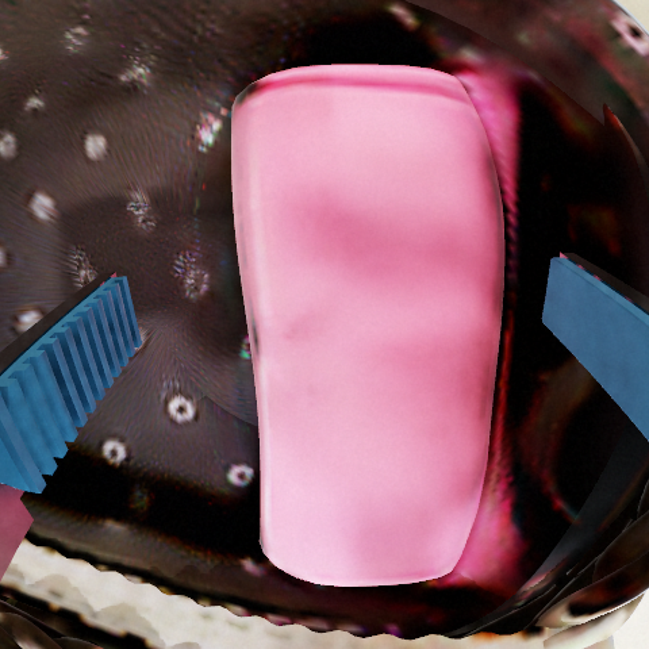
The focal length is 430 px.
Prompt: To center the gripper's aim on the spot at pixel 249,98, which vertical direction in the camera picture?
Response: Up.

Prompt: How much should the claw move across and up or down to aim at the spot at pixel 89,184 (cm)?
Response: 10.0 centimeters left / 2.0 centimeters up.

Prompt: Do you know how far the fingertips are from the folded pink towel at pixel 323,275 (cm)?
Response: 1.5 centimeters.

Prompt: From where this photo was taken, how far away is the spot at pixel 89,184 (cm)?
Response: 14.9 centimeters.

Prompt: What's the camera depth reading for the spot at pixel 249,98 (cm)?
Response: 10.5 centimeters.

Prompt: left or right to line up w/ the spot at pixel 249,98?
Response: Left.

